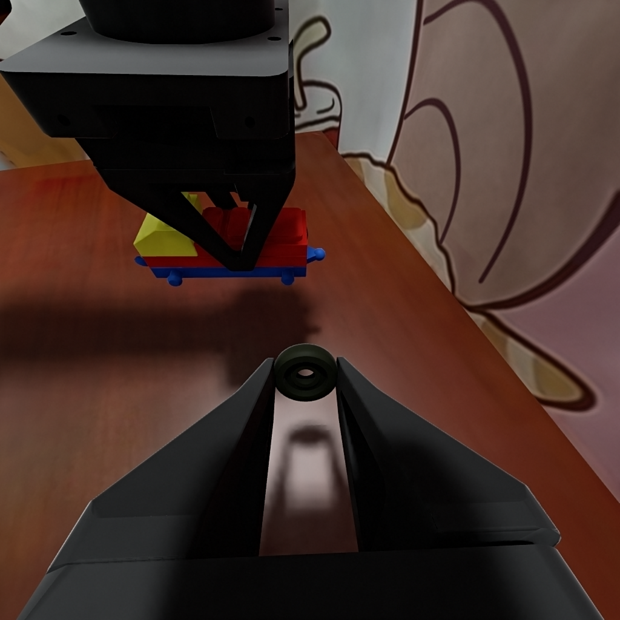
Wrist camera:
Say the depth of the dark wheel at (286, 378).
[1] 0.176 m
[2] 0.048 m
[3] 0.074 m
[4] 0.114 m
[4]
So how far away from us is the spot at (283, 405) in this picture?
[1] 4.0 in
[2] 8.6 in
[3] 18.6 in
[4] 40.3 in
[2]
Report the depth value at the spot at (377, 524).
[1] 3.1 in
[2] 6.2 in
[1]
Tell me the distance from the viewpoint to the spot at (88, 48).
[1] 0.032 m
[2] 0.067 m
[2]
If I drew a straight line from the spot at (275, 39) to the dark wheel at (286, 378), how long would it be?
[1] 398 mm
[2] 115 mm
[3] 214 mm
[2]
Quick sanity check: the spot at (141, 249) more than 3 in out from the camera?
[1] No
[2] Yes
[2]
